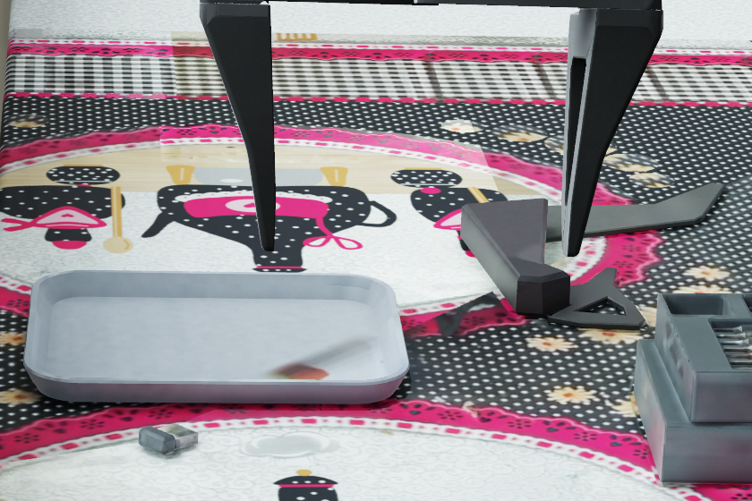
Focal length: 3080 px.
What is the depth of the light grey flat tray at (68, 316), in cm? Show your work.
Actual size ≈ 15.0 cm
Opposite edges: (26, 335), (404, 338)
Size in pixels = √((404 − 26)² + (338 − 335)²) = 378 px
Distance from the camera = focal length × actual size / size in pixels = 3080 × 15.0 / 378 = 122.2 cm
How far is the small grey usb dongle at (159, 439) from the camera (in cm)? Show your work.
Actual size ≈ 2.2 cm
Opposite edges: (138, 441), (197, 437)
Size in pixels = √((197 − 138)² + (441 − 437)²) = 59 px
Distance from the camera = focal length × actual size / size in pixels = 3080 × 2.2 / 59 = 114.8 cm
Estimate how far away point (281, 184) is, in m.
1.45
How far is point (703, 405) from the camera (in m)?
1.13
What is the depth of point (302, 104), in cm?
157.3
